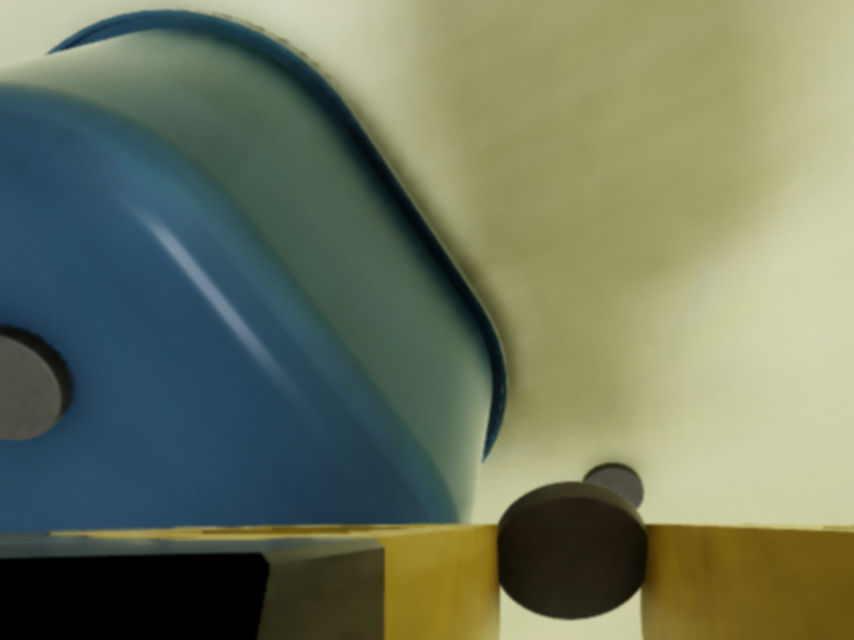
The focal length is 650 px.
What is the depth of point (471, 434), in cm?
14.5
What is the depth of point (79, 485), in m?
0.111
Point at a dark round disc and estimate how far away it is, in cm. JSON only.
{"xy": [587, 573], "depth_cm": 7.9}
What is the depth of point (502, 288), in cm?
17.9
